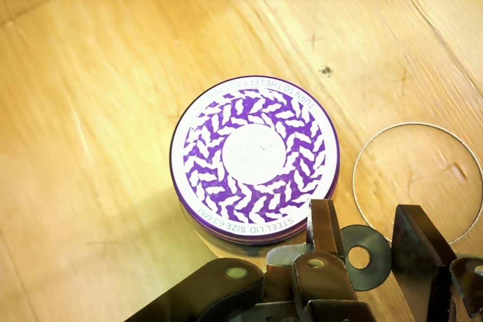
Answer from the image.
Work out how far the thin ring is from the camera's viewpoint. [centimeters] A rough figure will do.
Approximately 34 cm
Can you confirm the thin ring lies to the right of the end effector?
Yes
